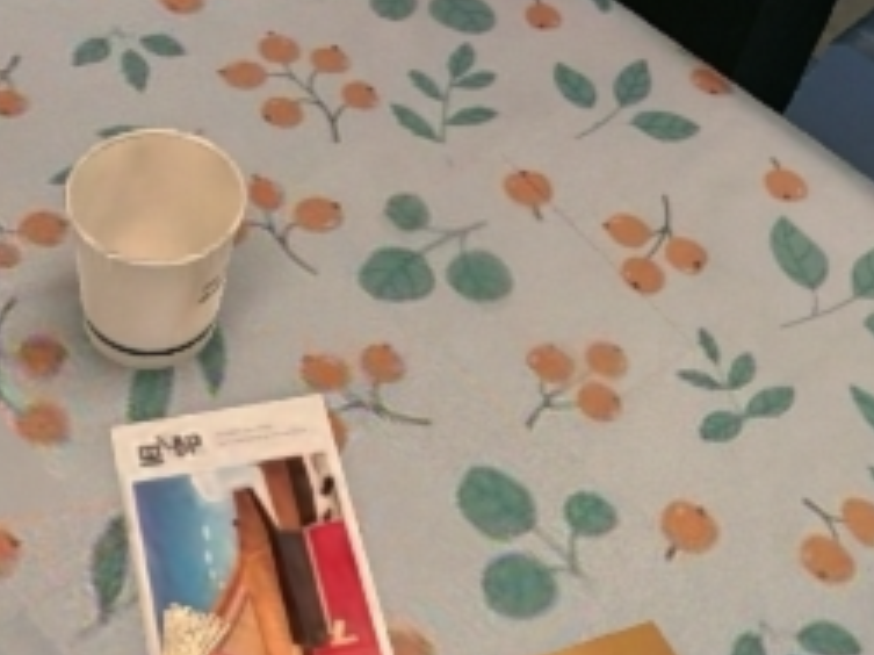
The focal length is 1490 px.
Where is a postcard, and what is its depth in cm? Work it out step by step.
Position in the image: (290, 548)
Opposite edges: (136, 586), (361, 541)
Apparent size = sqrt((361 - 136)**2 + (586 - 541)**2) = 229 px
Actual size ~ 9.2 cm
Distance = focal length * actual size / apparent size = 1490 * 9.2 / 229 = 59.9 cm
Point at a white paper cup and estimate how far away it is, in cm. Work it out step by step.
Position in the image: (158, 297)
Opposite edges: (154, 128), (154, 369)
Apparent size = 369 - 128 = 241 px
Actual size ~ 10.3 cm
Distance = focal length * actual size / apparent size = 1490 * 10.3 / 241 = 63.7 cm
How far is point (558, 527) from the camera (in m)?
0.63
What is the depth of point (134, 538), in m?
0.60
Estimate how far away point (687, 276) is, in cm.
72.2
